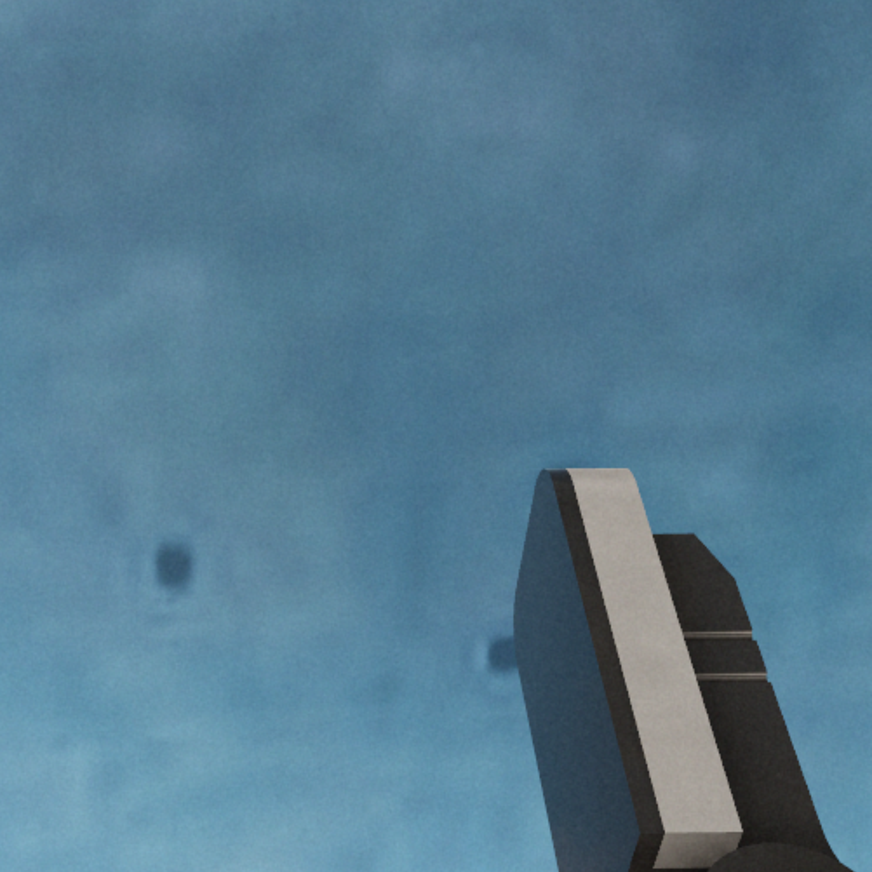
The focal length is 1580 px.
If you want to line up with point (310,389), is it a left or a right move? right
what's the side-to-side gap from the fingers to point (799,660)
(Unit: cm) right: 10.4 cm
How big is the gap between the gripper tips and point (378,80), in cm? 14.2 cm
